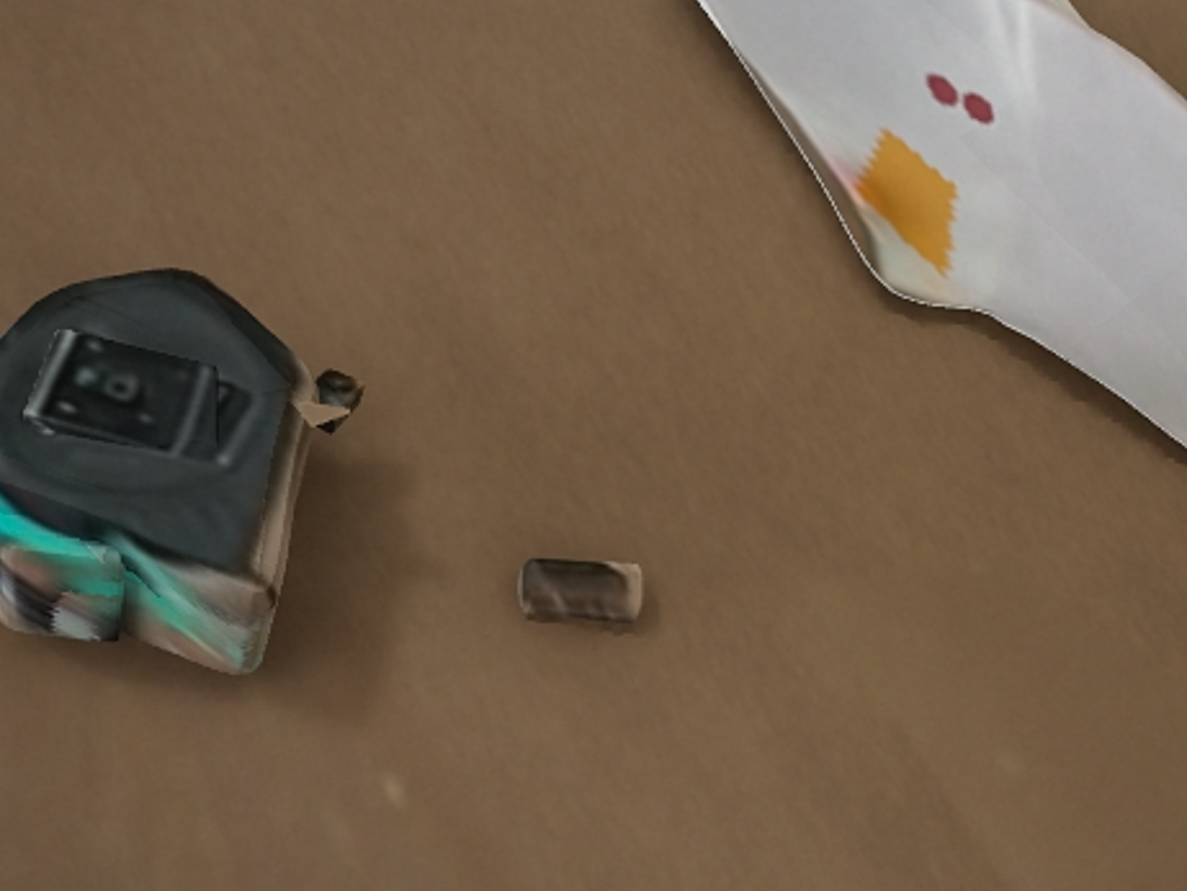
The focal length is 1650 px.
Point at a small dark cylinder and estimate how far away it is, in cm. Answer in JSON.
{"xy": [603, 583], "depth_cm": 37.3}
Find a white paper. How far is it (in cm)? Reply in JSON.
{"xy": [1116, 258], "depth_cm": 48.5}
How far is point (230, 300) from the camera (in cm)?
33.3
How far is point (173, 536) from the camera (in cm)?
30.8
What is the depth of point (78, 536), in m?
0.307
